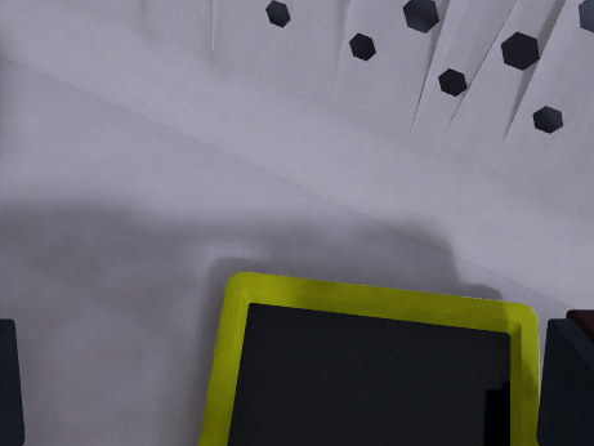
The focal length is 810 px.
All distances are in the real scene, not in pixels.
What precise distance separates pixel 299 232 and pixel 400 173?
0.021 metres

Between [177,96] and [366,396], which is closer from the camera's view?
[366,396]

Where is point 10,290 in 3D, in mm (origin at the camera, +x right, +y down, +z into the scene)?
(-52, 12, 146)

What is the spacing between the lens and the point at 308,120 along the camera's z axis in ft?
0.491

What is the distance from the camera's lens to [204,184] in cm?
15.4

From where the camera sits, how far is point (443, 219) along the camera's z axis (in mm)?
147

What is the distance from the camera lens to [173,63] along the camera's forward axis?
0.155m

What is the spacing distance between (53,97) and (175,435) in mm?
73

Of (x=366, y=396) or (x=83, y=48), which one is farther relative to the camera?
(x=83, y=48)

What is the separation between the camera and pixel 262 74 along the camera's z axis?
0.484ft

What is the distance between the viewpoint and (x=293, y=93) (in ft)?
0.484

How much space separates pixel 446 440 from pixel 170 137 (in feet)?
0.249

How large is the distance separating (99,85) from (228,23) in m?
0.035

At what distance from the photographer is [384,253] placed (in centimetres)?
14.8

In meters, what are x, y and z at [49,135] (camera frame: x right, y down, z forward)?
(-0.049, -0.017, 0.159)

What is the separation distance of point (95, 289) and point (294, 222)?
0.038 metres

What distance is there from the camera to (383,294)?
137 mm

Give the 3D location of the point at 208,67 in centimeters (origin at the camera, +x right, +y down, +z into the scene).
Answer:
(-1.7, -2.9, 15.2)

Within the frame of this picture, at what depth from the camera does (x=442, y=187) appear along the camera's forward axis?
0.145 m
